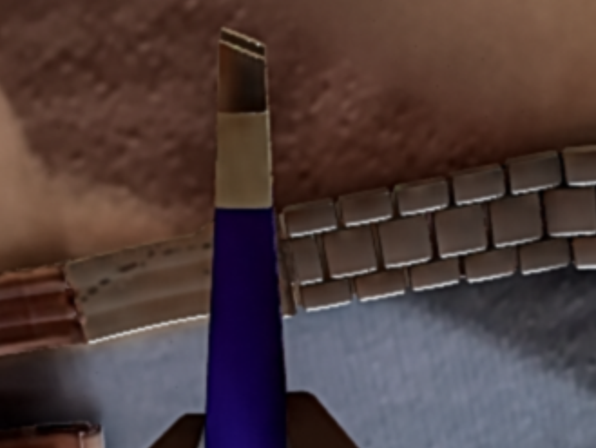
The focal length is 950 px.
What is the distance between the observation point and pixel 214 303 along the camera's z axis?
3.96 inches

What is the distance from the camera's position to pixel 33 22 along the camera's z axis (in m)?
0.139

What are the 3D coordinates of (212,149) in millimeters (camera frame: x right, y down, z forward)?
(-13, -12, 149)

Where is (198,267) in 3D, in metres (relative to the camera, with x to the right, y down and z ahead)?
(-0.016, 0.007, 0.156)

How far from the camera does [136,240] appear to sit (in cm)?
15.5

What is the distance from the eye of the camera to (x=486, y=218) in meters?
0.154

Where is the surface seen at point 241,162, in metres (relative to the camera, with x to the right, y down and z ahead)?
(-0.006, -0.006, 0.093)

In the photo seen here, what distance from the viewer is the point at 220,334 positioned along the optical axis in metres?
0.102

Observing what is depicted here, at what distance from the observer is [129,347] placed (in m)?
0.163

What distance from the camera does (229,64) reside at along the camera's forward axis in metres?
0.089

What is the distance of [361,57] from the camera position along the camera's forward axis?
0.144 metres

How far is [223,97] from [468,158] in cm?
7.0

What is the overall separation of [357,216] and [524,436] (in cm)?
5.4

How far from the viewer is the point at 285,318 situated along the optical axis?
16.2 cm
